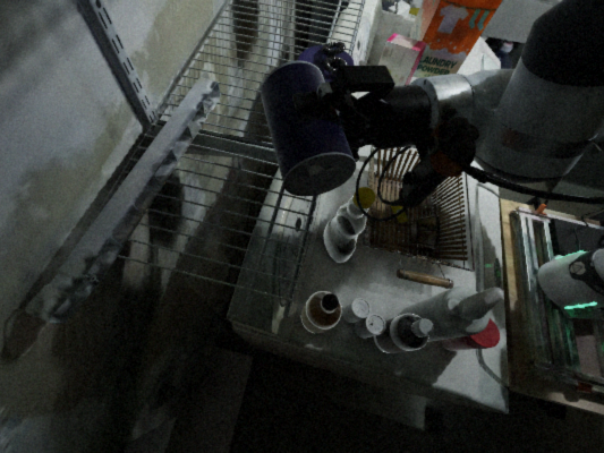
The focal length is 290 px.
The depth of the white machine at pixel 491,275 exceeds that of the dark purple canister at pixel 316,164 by 496 mm.
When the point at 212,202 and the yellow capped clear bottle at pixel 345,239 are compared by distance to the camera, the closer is the yellow capped clear bottle at pixel 345,239.
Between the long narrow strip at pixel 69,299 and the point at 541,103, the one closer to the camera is the point at 541,103.
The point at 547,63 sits 269 mm from the camera.
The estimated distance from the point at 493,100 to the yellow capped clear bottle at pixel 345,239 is 354 mm.
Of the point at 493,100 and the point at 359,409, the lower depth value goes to the point at 493,100.
